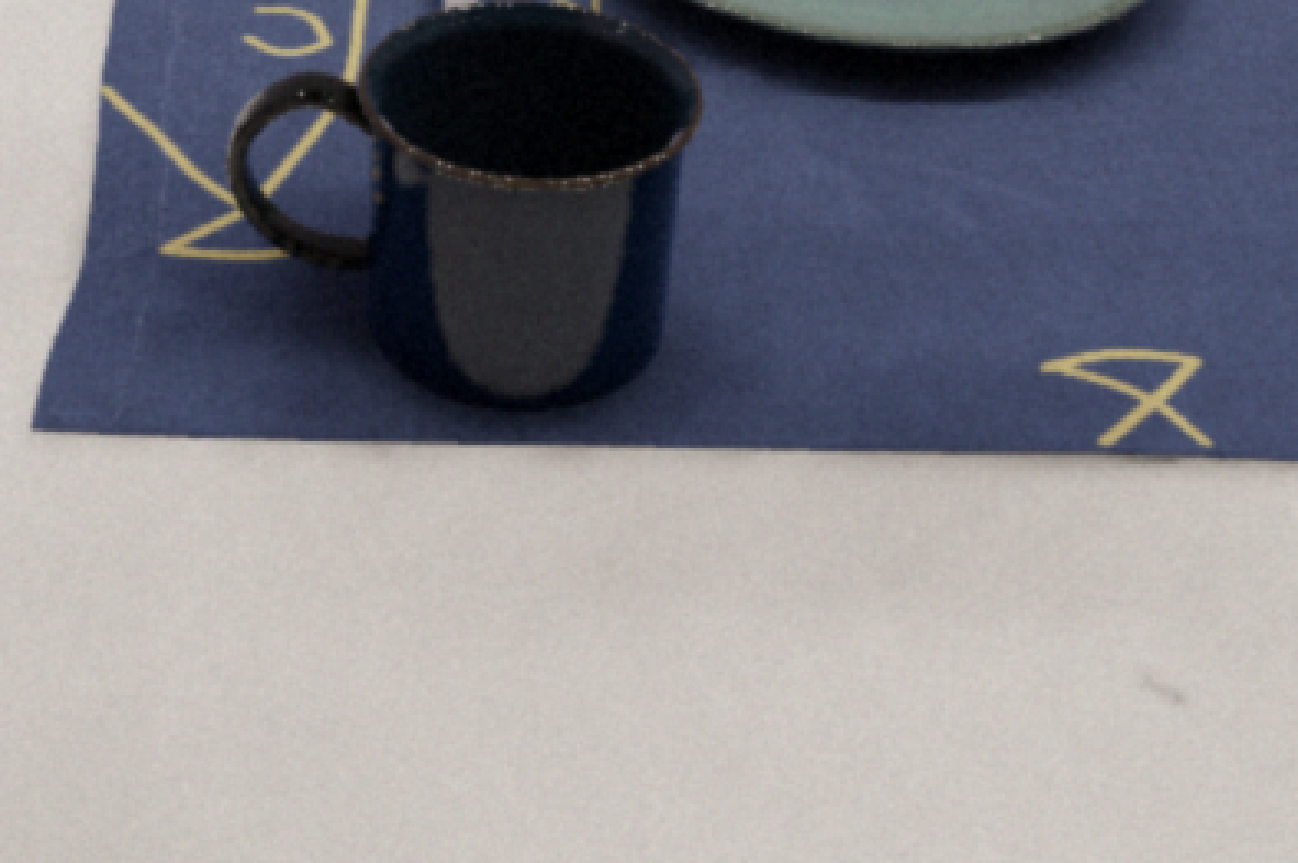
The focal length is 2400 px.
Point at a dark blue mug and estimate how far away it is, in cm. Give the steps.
Position in the image: (479, 248)
Endpoints: (227, 154), (675, 233)
Span in pixels = √((675 − 227)² + (233 − 154)²) = 455 px
Actual span ≈ 12.3 cm
Depth = focal length × actual span ÷ span in pixels = 2400 × 12.3 ÷ 455 = 64.9 cm
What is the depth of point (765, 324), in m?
0.699
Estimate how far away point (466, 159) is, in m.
0.701
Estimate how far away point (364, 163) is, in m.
0.753
